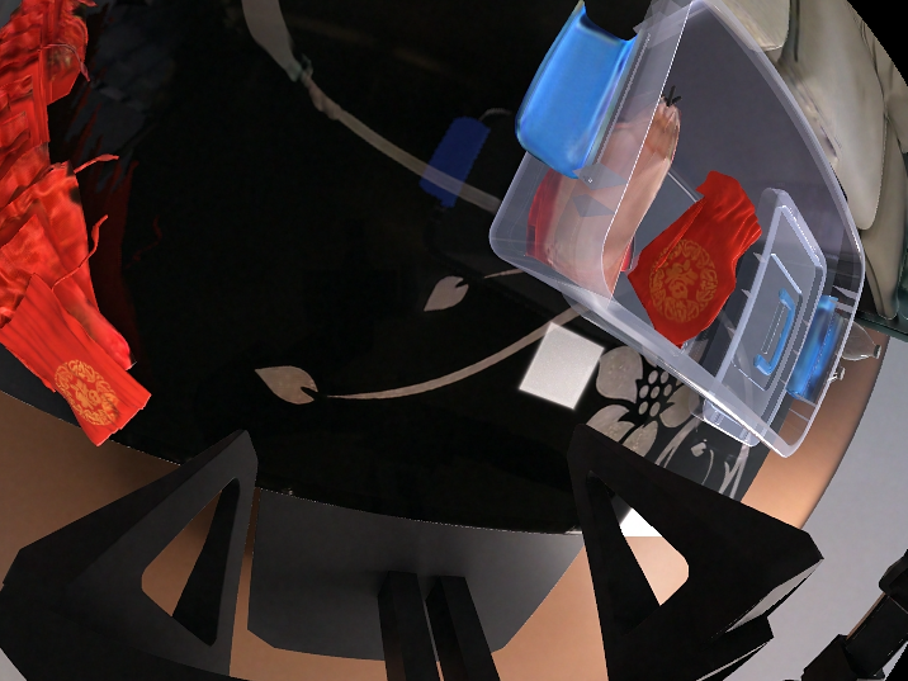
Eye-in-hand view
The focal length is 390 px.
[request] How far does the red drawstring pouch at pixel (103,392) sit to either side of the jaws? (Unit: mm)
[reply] I'd say 231 millimetres left.
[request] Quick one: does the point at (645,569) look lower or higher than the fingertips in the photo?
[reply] In the photo, the point at (645,569) appears lower than the fingertips.
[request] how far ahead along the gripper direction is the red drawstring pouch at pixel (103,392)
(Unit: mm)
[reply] 101 millimetres ahead.
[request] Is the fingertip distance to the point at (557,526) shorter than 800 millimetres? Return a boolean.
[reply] true
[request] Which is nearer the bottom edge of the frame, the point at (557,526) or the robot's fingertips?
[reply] The point at (557,526) is nearer the bottom of the frame than the robot's fingertips.
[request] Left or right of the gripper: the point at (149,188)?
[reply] It's left for the point at (149,188).
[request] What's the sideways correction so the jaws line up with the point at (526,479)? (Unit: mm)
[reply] 102 millimetres right, roughly.
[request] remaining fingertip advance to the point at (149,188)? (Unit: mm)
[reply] That'd be 158 millimetres.
